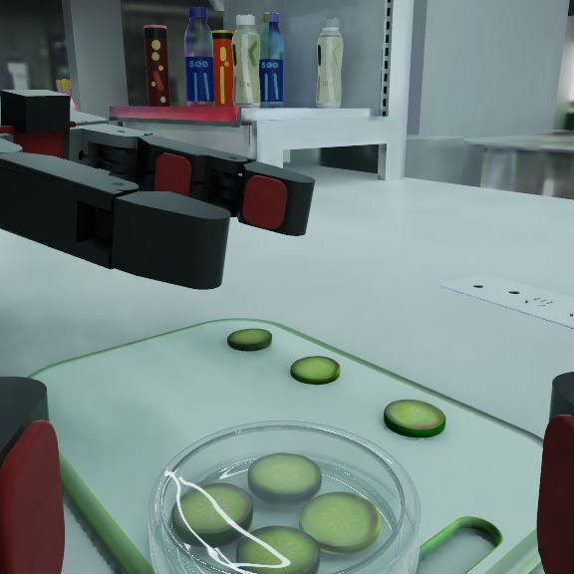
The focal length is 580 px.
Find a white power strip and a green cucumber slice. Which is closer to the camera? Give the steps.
White power strip: pixel (544, 305), depth: about 51.6 cm
Green cucumber slice: pixel (413, 425), depth: about 30.8 cm
Comparison: 30.8 < 51.6
Answer: green cucumber slice
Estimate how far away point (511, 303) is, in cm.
52.2
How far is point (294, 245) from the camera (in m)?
0.745
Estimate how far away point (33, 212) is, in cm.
31.5
